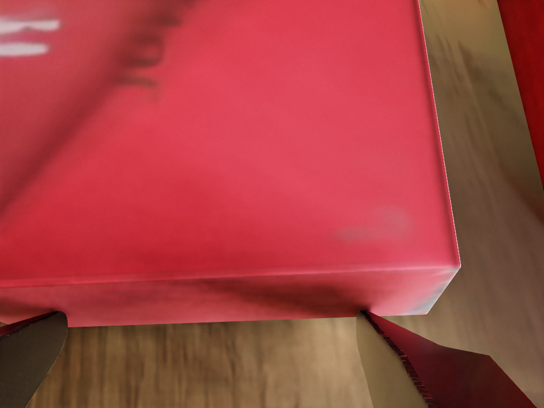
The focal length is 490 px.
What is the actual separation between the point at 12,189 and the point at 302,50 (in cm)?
6.1

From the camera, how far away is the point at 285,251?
0.079 m

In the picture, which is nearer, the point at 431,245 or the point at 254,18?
the point at 431,245

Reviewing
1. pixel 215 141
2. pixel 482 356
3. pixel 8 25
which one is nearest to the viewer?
pixel 482 356

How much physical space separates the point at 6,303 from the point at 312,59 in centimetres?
7.5

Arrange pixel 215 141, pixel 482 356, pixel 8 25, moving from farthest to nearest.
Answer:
1. pixel 8 25
2. pixel 215 141
3. pixel 482 356

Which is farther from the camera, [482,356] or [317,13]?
[317,13]

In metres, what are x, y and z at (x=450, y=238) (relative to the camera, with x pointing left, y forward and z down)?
(-0.027, 0.076, 0.005)

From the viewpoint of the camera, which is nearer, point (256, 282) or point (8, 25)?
point (256, 282)

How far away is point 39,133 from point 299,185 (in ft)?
0.176

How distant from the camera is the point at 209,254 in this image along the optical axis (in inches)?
3.21

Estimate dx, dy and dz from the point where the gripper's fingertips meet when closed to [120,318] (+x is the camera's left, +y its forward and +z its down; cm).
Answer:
(2.0, 0.2, 0.0)

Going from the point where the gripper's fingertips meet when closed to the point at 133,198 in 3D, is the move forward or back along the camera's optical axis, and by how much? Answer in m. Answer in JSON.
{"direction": "back", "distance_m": 0.018}

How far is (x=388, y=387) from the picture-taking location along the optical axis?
0.248ft

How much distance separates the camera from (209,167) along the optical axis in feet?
0.288

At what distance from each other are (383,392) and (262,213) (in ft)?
0.114

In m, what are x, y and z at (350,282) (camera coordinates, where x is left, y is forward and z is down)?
(-0.013, 0.081, 0.013)

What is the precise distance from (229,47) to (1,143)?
49 millimetres

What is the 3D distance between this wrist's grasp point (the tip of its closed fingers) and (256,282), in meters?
0.029

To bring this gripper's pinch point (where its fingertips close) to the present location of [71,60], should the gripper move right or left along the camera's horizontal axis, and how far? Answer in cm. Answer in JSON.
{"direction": "left", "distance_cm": 2.9}

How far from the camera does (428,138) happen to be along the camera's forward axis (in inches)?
3.26

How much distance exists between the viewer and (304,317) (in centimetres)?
10.7

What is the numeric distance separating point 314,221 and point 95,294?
0.138 feet

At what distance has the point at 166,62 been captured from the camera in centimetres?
9.9

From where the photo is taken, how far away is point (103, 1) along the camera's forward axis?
4.27 inches

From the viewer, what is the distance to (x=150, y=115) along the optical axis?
0.310ft

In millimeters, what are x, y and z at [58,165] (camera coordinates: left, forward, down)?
(40, 94, -7)
